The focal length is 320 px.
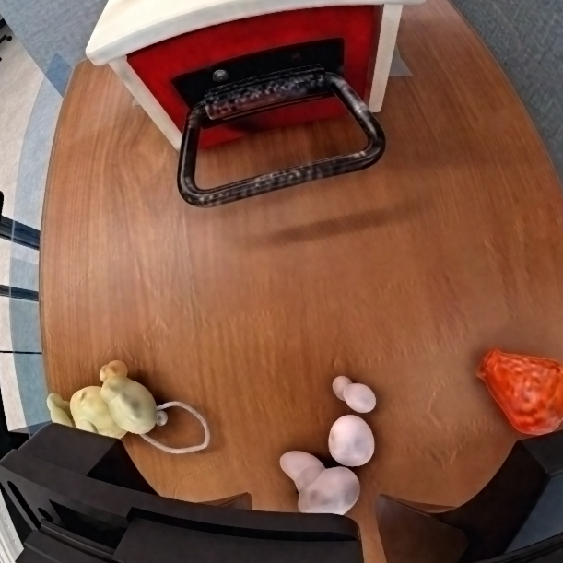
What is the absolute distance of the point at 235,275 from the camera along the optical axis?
0.573ft

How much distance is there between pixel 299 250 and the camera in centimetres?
17.2

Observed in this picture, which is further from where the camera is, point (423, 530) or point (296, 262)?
point (296, 262)

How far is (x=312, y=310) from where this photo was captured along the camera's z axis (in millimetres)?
165

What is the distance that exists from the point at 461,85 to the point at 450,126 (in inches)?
1.85

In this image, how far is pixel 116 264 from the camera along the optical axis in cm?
18.8

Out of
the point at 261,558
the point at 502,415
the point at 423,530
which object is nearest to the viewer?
the point at 261,558

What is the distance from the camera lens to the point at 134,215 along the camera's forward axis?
0.628ft

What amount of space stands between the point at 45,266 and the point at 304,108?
214 mm

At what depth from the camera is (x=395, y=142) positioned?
0.175m

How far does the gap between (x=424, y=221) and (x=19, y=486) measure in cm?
19.3

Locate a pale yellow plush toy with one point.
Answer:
(94, 414)

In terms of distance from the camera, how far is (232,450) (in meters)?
0.159

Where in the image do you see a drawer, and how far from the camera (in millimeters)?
(292, 59), 128 millimeters

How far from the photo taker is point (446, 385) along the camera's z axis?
0.487 feet

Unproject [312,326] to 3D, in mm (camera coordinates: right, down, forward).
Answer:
(16, 23, 164)

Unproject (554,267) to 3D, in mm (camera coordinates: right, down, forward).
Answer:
(169, -11, 148)

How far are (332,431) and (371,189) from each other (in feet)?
0.428

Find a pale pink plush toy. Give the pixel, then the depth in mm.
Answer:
(333, 498), 118 mm

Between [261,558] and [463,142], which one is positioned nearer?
[261,558]
